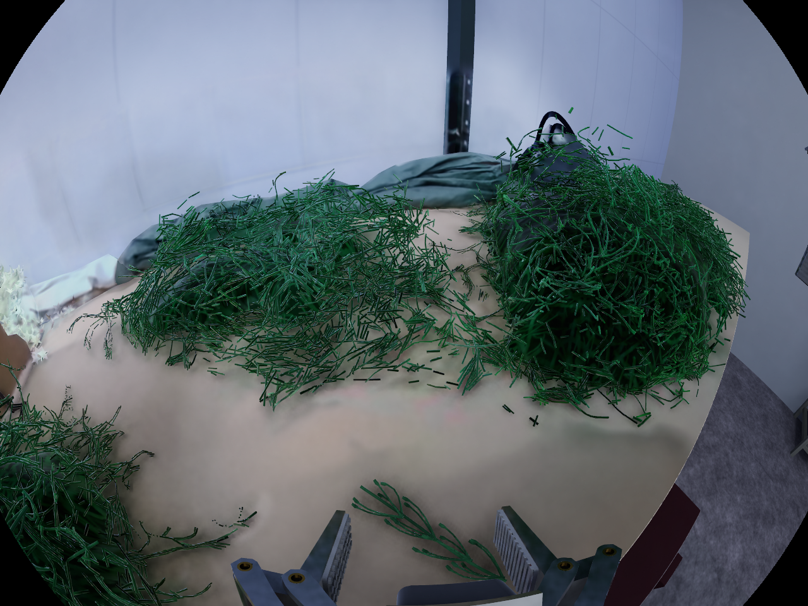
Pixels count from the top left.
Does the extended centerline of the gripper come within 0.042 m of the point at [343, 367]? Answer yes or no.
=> No.
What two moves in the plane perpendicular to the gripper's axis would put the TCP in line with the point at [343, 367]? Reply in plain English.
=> To center the point at [343, 367] on the tool axis, the gripper moves 0.066 m left and 0.077 m up.
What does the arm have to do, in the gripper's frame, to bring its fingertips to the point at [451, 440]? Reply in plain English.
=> Roughly 0.026 m right, 0.023 m up and 0.078 m forward.
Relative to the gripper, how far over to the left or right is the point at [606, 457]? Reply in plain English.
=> Probably 0.156 m right.
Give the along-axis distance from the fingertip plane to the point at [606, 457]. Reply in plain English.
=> 0.056 m in the pointing direction.
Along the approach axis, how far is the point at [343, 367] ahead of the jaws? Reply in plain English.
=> 0.131 m along the approach axis.
